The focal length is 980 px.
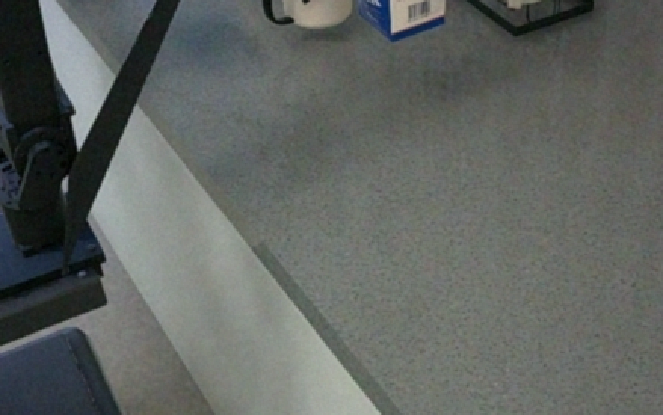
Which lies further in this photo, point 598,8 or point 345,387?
point 598,8

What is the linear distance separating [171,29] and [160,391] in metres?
0.87

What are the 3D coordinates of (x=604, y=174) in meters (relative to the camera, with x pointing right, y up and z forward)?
(0.290, 0.035, 1.036)

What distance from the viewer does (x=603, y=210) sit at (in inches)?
39.05

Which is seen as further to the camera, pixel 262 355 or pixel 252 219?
pixel 262 355

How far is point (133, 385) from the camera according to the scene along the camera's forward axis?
1.97 m

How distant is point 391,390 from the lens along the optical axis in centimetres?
83.1

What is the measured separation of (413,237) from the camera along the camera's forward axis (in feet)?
3.21

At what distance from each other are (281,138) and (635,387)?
1.634ft

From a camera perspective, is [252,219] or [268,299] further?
[268,299]

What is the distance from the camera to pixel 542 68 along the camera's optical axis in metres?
1.20

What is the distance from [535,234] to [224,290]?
0.58m

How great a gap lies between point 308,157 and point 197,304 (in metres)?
0.62

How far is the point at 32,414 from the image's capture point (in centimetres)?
157.2

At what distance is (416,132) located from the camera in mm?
1118

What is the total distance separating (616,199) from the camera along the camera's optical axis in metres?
1.00

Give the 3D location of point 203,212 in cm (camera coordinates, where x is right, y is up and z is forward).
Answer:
(-17.7, -0.6, 135.2)
